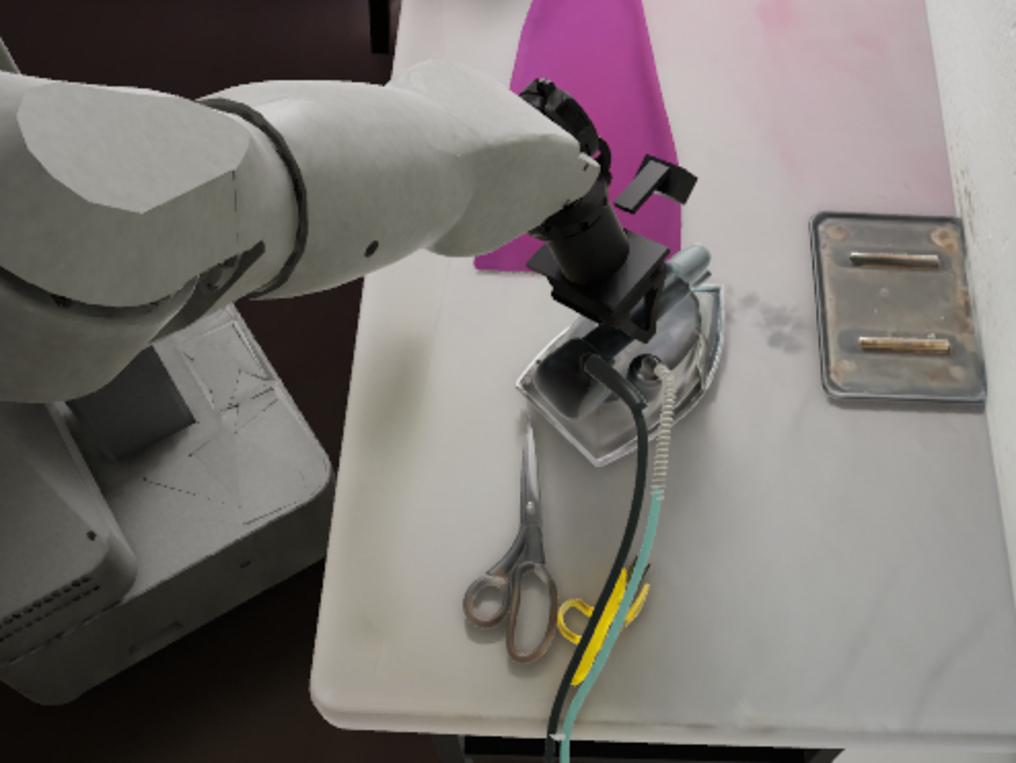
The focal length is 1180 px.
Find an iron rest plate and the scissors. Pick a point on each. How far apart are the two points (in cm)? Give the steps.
Iron rest plate: at (905, 315), depth ≈ 115.6 cm
Scissors: at (500, 570), depth ≈ 101.3 cm
Difference in the image plane ≈ 44.9 cm
Depth difference = 115.6 − 101.3 = 14.3 cm
Total distance = √(difference in the image plane² + depth difference²) = √(44.9² + 14.3²) = 47.1 cm
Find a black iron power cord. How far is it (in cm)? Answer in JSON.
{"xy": [615, 381], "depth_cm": 90.2}
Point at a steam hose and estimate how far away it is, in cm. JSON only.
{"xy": [622, 613], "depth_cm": 91.2}
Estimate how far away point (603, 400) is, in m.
1.00
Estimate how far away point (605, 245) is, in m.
0.89
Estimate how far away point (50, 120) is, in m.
0.42
